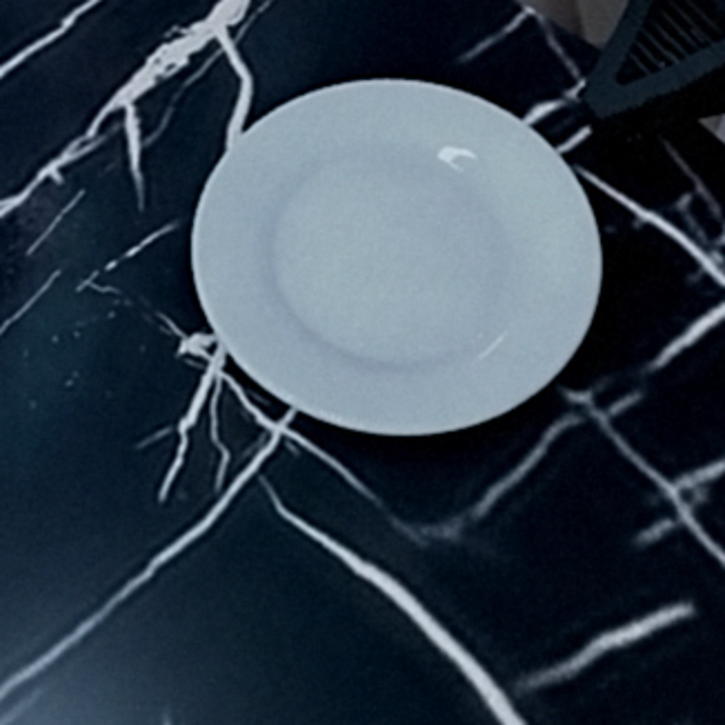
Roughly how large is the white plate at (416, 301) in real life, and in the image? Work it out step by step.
Real size ≈ 15.4 cm
Edge pixels: (191, 257), (602, 257)
Apparent size = 602 − 191 = 411 px
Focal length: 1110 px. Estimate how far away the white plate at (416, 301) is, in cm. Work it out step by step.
Distance from the camera = focal length × real size ÷ apparent size = 1110 × 15.4 ÷ 411 = 41.6 cm
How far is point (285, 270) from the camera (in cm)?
42.5
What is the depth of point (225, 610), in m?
0.36
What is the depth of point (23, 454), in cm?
39.1
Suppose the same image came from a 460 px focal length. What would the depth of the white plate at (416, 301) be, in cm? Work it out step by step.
Distance from the camera = focal length × real size ÷ apparent size = 460 × 15.4 ÷ 411 = 17.2 cm
